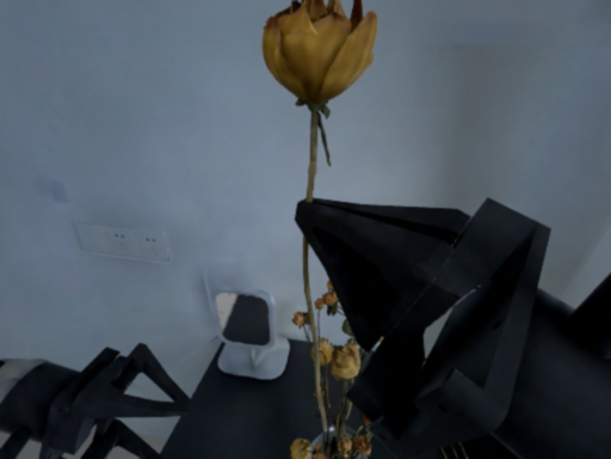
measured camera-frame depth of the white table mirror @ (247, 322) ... 61 centimetres
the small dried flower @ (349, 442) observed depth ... 33 centimetres
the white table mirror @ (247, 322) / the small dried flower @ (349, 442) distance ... 34 centimetres
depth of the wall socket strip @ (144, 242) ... 69 centimetres
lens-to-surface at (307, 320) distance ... 36 centimetres
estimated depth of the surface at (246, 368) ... 69 centimetres
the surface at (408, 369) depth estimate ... 11 centimetres
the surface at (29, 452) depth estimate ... 112 centimetres
